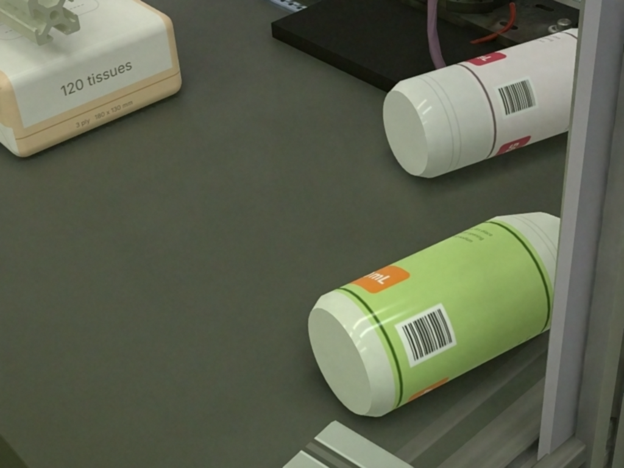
### Quick one: depth of the white bottle @ (482, 114)? No need to be exact. Write numbers in words.
Sixty centimetres.

### For point (242, 235) and the green bottle @ (452, 306), whose distance to the camera is larger?
Point (242, 235).

### Does the camera see point (570, 446) from a shorter distance than point (326, 263)?
Yes.

### For this image, is point (114, 166) less than 87 centimetres away from the camera?
Yes.

### Can you tell how far point (127, 336) is from the camera? No need to be exact. Write numbers in words.
Fifty-four centimetres.

### Tell me how far into the scene point (616, 124) sits, measured from the camera. No need to be exact. Write numbers in words.
Thirty-seven centimetres.

### Distance between the green bottle @ (452, 306) and point (570, 446) please
No need to be exact. Write numbers in words.
Eight centimetres.

